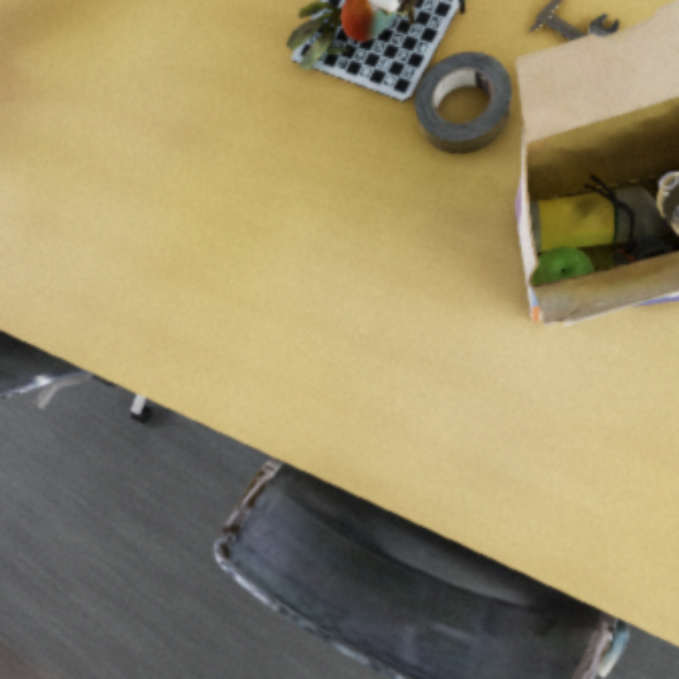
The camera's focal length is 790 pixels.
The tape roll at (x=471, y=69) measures 12.7 centimeters across.
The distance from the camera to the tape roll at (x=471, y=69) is 107.9 centimeters.
